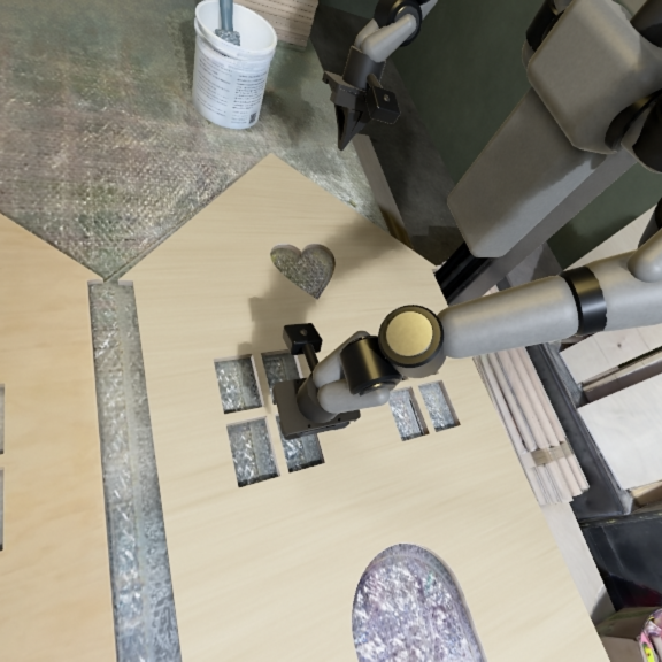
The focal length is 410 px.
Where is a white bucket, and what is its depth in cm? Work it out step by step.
Location: (223, 102)
Opposite edges: (194, 63), (270, 65)
Apparent span = √((270 - 194)² + (65 - 63)²) = 76 px
True span ≈ 15.3 cm
Depth = focal length × true span / apparent span = 410 × 15.3 / 76 = 82.5 cm
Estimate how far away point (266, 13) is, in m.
1.097
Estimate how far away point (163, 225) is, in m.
0.756
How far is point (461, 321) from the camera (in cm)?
38.9
